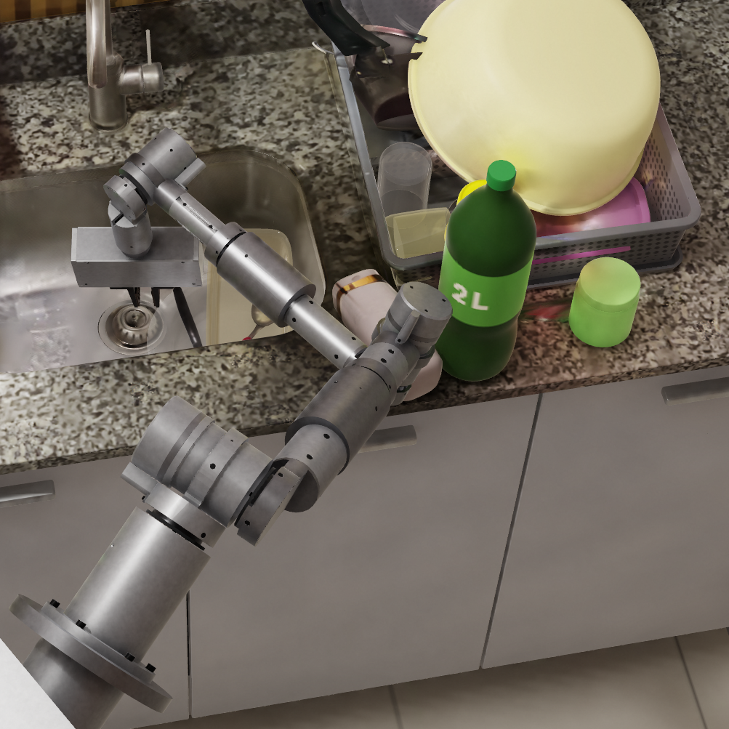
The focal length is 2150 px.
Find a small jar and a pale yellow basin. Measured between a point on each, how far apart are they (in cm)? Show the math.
Small jar: pixel (615, 296), depth ≈ 244.2 cm
Pale yellow basin: pixel (527, 57), depth ≈ 244.2 cm
Difference in the image plane ≈ 29.0 cm
Depth difference = 244.2 − 244.2 = 0.0 cm
Distance = √(difference in the image plane² + depth difference²) = √(29.0² + 0.0²) = 29.0 cm
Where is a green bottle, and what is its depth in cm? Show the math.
Location: (494, 256)
Opposite edges: (439, 276), (526, 289)
Apparent span = √((526 − 439)² + (289 − 276)²) = 88 px
Real span ≈ 9.5 cm
Distance from the camera = focal length × real span / apparent span = 2150 × 9.5 / 88 = 232.1 cm
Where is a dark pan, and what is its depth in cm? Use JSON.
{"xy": [371, 71], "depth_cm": 253.7}
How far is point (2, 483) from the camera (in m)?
2.457
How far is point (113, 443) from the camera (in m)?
2.398
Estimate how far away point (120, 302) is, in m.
2.743
